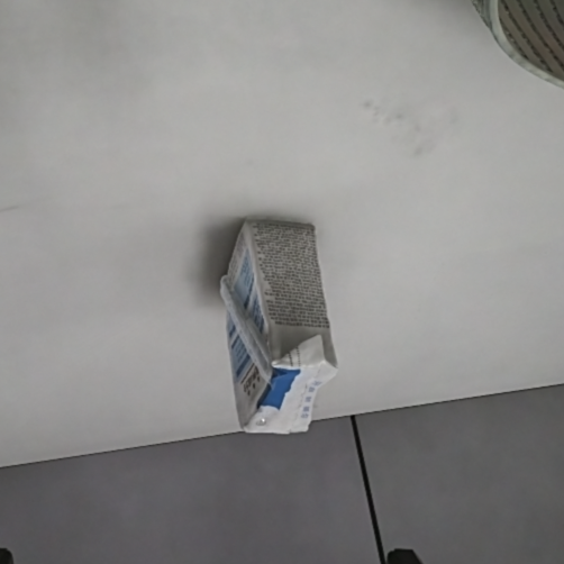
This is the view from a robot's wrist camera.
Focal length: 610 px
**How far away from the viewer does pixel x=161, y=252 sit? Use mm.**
365

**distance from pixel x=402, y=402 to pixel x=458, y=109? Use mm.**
282

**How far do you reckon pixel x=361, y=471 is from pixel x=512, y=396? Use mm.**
145

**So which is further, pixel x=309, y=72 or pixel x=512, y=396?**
pixel x=512, y=396

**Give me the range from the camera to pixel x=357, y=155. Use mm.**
331

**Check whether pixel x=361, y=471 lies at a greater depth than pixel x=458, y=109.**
yes

